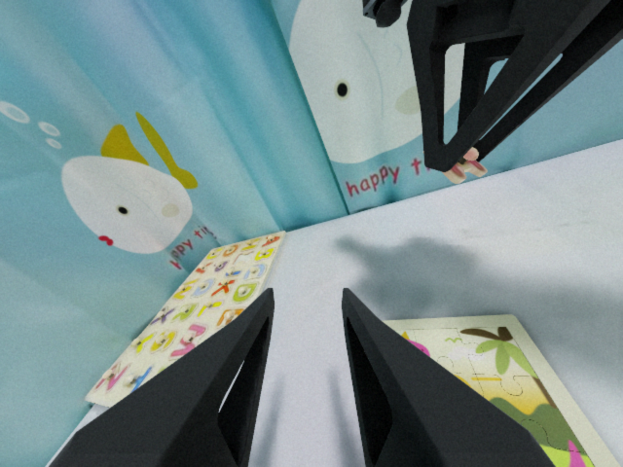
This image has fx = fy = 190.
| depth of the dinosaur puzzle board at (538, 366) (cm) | 11.4 |
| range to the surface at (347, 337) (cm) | 9.5 |
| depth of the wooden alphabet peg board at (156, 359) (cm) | 24.7 |
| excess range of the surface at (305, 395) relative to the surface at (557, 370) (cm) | 4.2 |
